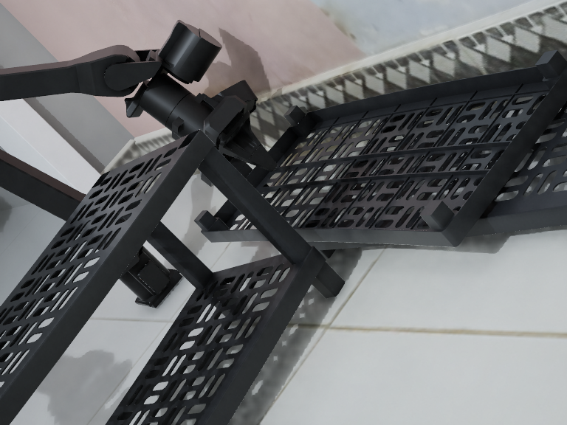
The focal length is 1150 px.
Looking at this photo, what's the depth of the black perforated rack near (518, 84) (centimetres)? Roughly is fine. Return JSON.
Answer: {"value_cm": 116}
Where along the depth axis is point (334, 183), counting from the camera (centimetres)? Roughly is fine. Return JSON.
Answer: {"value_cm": 132}
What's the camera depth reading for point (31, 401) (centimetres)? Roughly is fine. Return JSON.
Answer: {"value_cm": 169}
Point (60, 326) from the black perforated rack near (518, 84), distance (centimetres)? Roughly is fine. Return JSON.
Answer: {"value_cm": 52}
